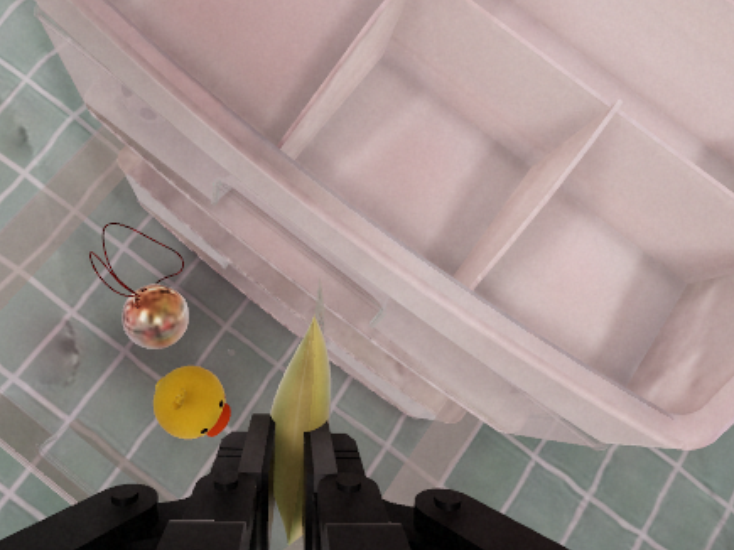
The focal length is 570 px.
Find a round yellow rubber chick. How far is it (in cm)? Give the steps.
Position in the image: (201, 410)
Opposite edges: (153, 402), (225, 402)
Size in the image = 225 - 153 = 72 px
True size: about 3.0 cm
Distance = focal length * true size / size in the image = 570 * 3.0 / 72 = 23.8 cm
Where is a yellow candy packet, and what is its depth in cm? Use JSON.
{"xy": [306, 378], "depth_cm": 14.3}
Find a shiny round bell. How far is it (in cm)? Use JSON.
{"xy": [149, 306], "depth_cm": 24.6}
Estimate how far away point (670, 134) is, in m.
0.184
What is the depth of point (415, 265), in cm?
13.6
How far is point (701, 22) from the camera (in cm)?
15.4
